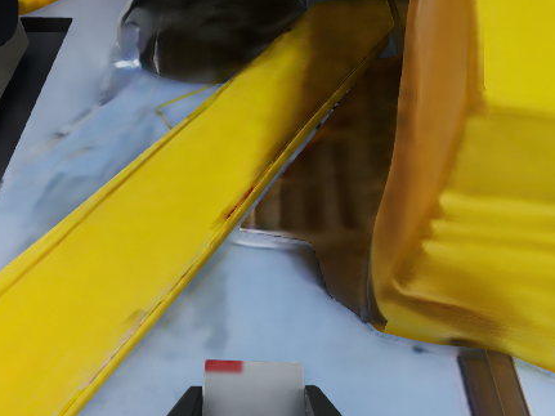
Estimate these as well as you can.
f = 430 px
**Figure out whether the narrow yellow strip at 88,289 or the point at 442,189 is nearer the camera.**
The point at 442,189

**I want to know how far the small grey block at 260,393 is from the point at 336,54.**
22.5 centimetres

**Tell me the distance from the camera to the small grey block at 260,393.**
10.3 centimetres

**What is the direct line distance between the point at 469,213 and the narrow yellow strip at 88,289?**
15.1 centimetres

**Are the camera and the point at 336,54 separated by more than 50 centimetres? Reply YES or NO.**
NO

